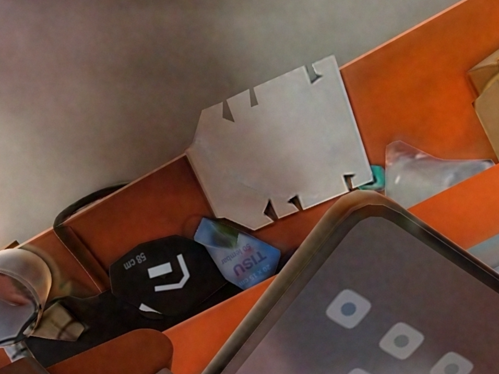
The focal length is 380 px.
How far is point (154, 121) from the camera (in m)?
0.941
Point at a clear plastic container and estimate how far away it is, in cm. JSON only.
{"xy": [8, 300], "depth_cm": 88.4}
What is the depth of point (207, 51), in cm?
90.2
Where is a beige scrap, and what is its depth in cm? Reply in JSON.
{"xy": [61, 326], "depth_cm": 79.5}
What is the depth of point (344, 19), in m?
0.897
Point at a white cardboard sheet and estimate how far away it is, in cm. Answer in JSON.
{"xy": [322, 136], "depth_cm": 81.3}
